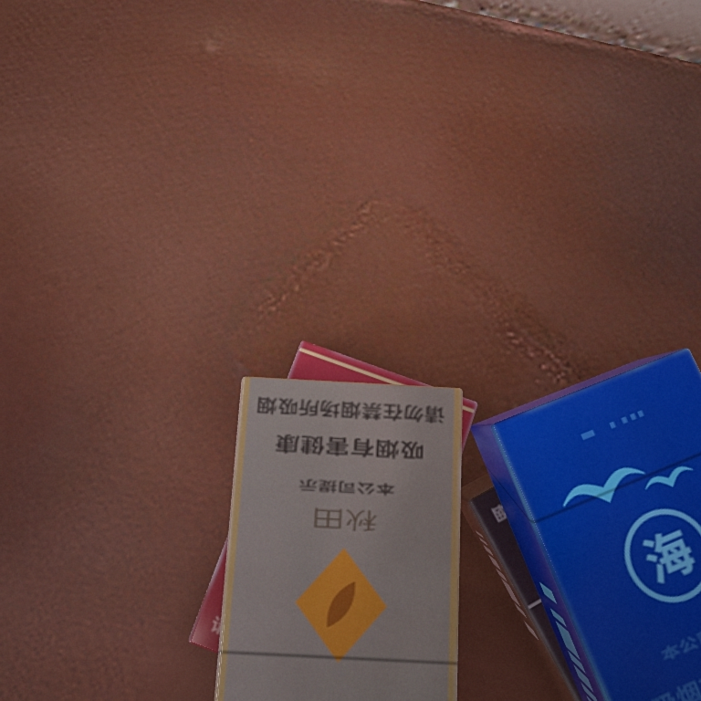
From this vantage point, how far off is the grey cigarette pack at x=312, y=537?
Around 124 mm.
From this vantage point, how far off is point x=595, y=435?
Around 129 mm.
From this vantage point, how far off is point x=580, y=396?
Around 131 mm.
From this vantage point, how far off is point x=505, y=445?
Around 128 mm.
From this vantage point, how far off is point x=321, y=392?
Around 130 mm.
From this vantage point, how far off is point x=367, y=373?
Around 154 mm.
